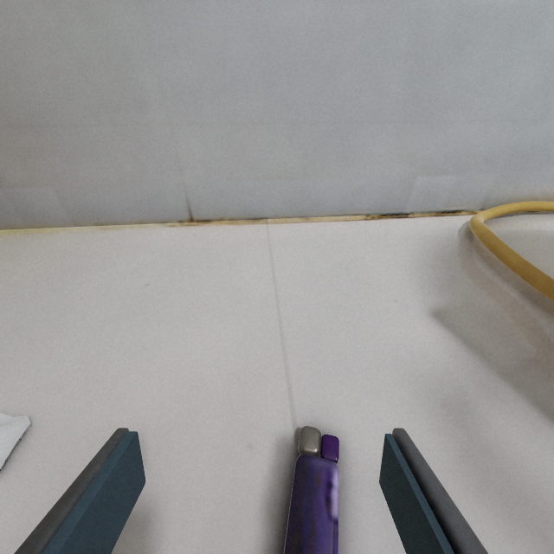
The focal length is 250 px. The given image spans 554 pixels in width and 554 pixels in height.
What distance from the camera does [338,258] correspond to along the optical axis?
293 mm

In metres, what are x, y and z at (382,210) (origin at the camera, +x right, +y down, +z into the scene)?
(0.159, -0.100, 0.372)

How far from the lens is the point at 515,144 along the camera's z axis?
328 millimetres

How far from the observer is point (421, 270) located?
0.276 metres

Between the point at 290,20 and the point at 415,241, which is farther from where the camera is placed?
the point at 415,241

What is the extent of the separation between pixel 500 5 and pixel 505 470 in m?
0.400

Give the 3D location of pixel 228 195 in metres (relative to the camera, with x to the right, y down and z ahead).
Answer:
(-0.065, -0.111, 0.335)

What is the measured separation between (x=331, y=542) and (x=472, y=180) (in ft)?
1.440

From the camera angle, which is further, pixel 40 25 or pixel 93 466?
pixel 40 25

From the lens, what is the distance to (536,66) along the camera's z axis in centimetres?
27.5

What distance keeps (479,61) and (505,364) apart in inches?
12.43

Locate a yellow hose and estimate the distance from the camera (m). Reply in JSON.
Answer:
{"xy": [505, 253], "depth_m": 0.259}

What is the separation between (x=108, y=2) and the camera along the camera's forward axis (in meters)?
0.216

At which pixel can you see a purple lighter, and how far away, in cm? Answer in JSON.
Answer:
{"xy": [308, 491], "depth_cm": 12.1}

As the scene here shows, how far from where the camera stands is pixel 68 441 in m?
0.147

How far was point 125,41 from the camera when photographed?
9.17 inches

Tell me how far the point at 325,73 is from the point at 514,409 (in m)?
0.337

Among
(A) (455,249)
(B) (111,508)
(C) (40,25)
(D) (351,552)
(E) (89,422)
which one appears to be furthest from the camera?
(A) (455,249)

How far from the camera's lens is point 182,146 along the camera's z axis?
29.3 centimetres
